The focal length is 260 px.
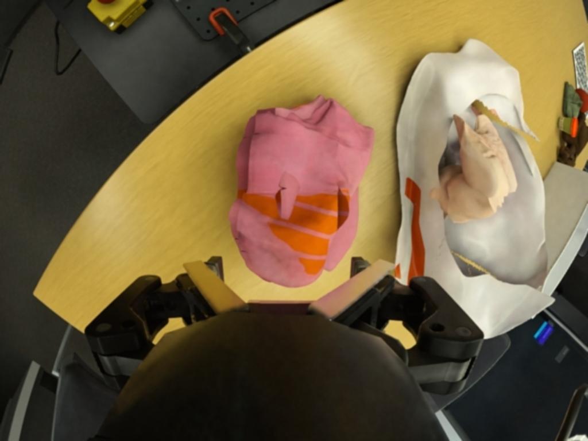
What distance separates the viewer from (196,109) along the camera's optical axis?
21.9cm

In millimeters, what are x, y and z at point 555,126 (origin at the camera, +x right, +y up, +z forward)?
(720, 258, 413)

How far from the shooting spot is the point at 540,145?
1.352 ft

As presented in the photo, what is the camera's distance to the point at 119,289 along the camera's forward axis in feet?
0.893

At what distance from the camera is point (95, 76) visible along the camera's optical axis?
82.6cm

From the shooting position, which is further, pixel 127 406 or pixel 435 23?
pixel 435 23

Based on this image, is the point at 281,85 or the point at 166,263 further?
the point at 166,263

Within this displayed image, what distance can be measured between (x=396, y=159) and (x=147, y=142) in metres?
0.289

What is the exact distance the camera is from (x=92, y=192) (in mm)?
1056

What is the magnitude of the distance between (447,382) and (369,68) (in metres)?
0.290

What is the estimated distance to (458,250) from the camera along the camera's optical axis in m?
0.331

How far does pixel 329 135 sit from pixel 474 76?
0.223 meters

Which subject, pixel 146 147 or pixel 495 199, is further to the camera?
pixel 495 199

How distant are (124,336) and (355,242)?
0.311m

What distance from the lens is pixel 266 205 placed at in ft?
0.646

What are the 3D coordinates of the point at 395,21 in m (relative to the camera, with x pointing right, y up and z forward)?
(0.120, 0.235, 0.225)

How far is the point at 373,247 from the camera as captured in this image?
361 millimetres
